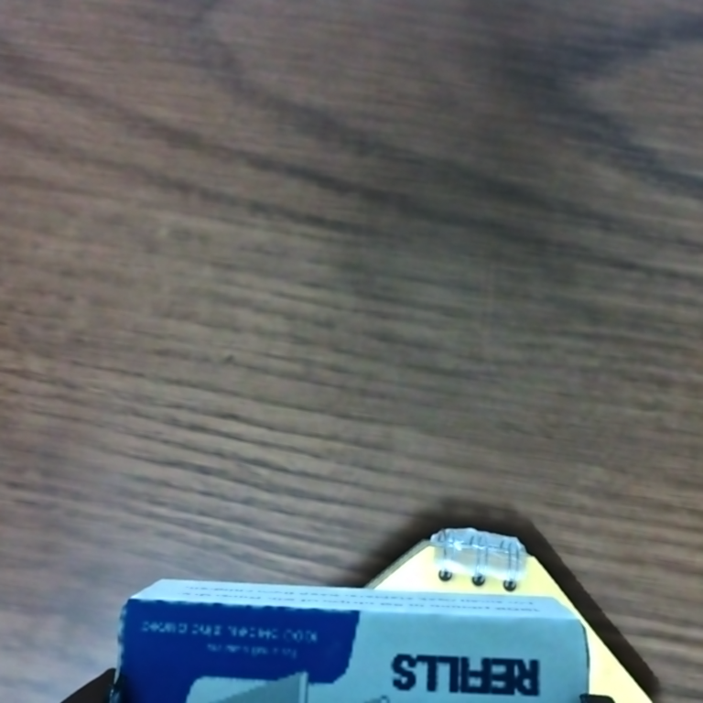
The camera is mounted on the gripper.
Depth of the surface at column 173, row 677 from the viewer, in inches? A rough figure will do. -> 3 inches.
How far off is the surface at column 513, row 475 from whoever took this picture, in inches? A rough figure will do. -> 8 inches.
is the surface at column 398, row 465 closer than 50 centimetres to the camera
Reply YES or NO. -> YES.
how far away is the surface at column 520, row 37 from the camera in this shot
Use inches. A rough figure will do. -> 9 inches.
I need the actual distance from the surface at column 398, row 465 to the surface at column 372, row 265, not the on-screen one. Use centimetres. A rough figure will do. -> 6 centimetres.
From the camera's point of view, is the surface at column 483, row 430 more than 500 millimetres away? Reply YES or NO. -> NO.
